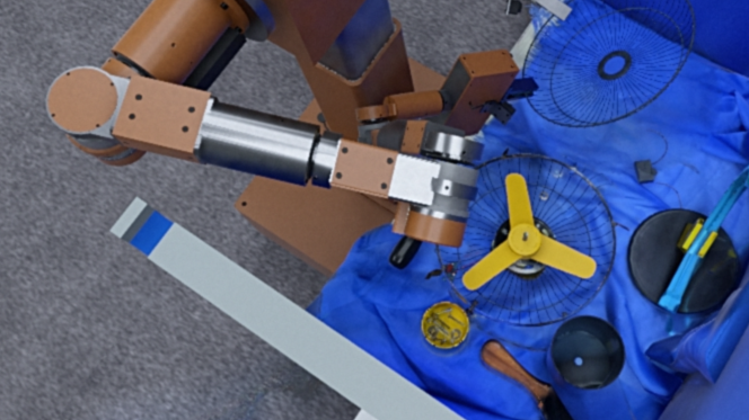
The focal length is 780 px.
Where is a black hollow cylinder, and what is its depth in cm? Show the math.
Position in the image: (598, 358)
Edges: (568, 391), (604, 319)
Apparent span = √((604 − 568)² + (391 − 319)²) = 80 px
Actual span ≈ 12.7 cm
Depth = focal length × actual span ÷ apparent span = 780 × 12.7 ÷ 80 = 123.8 cm
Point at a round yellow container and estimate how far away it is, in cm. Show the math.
Position in the image: (456, 314)
Edges: (422, 324), (467, 324)
Apparent span = 467 − 422 = 45 px
Actual span ≈ 7.5 cm
Depth = focal length × actual span ÷ apparent span = 780 × 7.5 ÷ 45 = 130.0 cm
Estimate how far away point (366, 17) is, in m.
1.169
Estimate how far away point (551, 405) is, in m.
1.214
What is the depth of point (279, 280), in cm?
209.5
